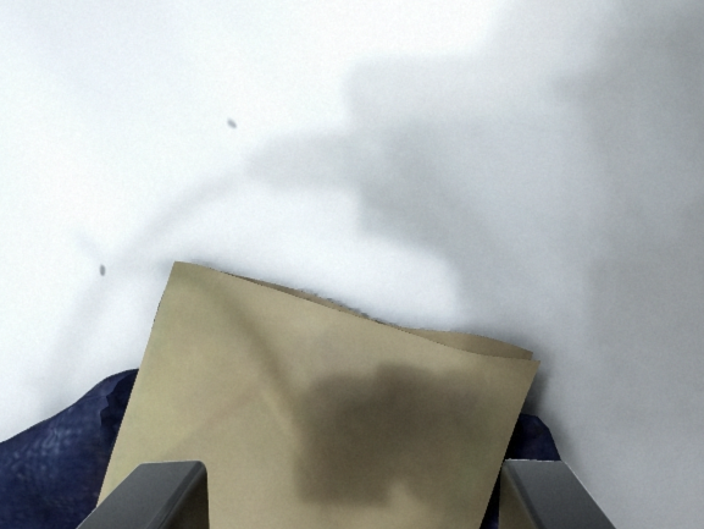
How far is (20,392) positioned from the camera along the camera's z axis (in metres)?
0.197

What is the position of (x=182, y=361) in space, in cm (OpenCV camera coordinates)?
(-4.7, 2.7, 16.8)

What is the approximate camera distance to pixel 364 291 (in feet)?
0.550

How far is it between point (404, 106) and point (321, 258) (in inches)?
1.82

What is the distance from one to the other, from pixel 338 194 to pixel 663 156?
3.25 inches

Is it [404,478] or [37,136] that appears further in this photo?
[37,136]

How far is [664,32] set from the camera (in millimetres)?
142

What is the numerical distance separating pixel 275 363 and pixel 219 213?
45 millimetres

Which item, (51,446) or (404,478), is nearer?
(404,478)

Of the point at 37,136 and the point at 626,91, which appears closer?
the point at 626,91

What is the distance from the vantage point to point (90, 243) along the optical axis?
18.2cm

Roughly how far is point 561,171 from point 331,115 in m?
0.061

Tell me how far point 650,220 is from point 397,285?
0.067 meters

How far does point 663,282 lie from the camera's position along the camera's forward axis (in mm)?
151

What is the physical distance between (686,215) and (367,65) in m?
0.089

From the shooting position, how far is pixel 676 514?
160 mm

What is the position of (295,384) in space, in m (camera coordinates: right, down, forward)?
(-0.015, 0.033, 0.162)

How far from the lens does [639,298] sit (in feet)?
0.501

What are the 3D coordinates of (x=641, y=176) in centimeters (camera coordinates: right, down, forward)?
(7.2, -2.2, 14.8)

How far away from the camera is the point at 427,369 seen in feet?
0.514

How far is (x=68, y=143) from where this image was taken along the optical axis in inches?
6.99
